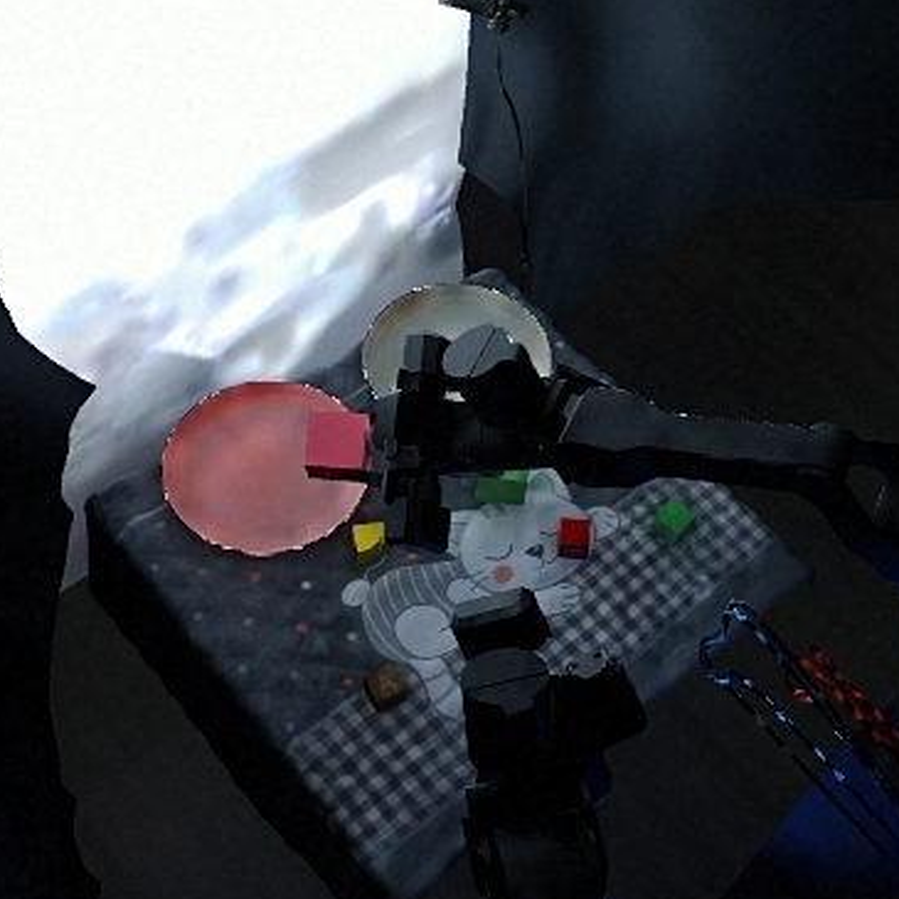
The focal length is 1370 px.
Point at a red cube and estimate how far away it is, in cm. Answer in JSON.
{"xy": [331, 449], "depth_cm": 118.3}
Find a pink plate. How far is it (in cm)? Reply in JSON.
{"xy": [232, 479], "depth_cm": 134.9}
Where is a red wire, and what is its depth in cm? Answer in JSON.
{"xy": [838, 676], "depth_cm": 95.5}
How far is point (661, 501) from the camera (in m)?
1.41
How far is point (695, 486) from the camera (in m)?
1.42
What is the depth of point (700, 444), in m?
1.04
